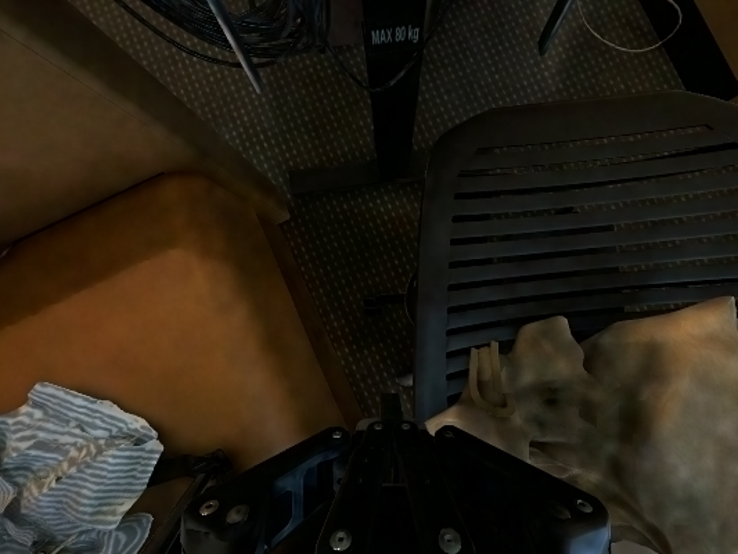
[INFO] farther one between the spot at 697,529 and the black office chair at 578,266: The black office chair at 578,266
[INFO] viewer distance to the spot at 35,183: 31.1 centimetres
[INFO] the spot at 661,450 depth (from camera): 19.1 centimetres
[INFO] the spot at 128,495 distance from lens: 27.6 centimetres
[INFO] depth to the spot at 630,348: 24.2 centimetres
[INFO] the spot at 456,176 camera depth: 28.2 centimetres
[INFO] the spot at 54,4 depth: 23.8 centimetres
[INFO] the black office chair at 578,266 / the spot at 697,529 distance: 24.3 centimetres
